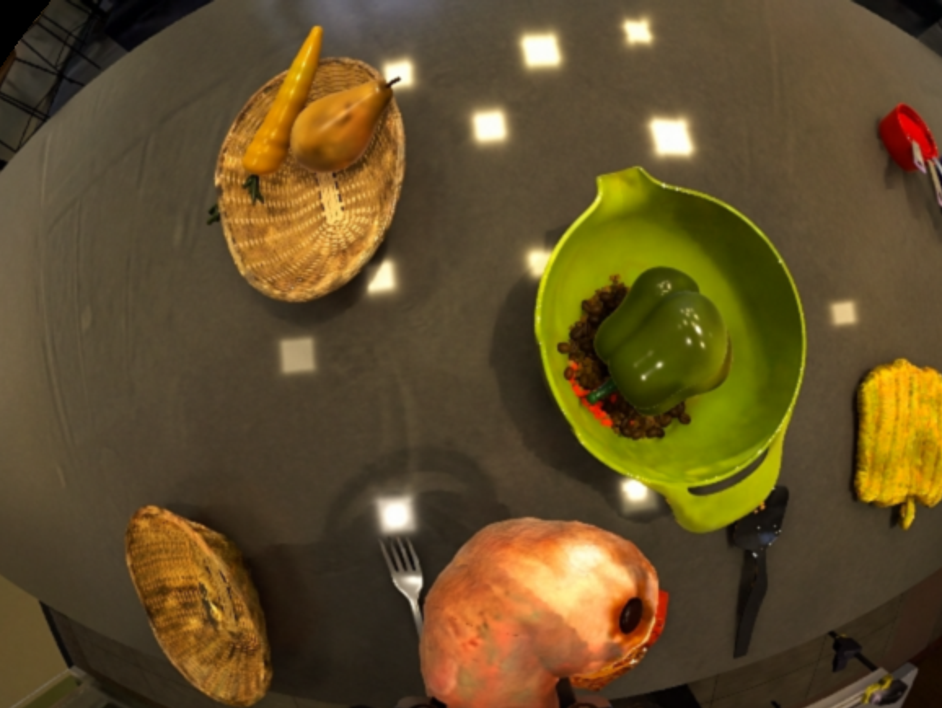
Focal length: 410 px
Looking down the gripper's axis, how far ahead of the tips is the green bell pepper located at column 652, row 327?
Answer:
54 mm
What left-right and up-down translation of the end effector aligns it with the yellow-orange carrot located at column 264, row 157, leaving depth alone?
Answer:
193 mm to the left, then 330 mm up
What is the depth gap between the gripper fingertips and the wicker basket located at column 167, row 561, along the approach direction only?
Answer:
167 mm
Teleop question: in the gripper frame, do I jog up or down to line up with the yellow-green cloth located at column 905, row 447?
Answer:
up
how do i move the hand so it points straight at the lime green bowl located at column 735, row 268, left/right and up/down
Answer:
175 mm to the right, then 233 mm up
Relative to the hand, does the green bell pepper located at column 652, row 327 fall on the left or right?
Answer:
right
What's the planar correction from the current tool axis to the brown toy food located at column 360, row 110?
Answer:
104 mm to the left, then 342 mm up
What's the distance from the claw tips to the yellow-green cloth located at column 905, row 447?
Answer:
449 mm
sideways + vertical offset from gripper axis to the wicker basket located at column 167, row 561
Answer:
360 mm to the left, then 32 mm down
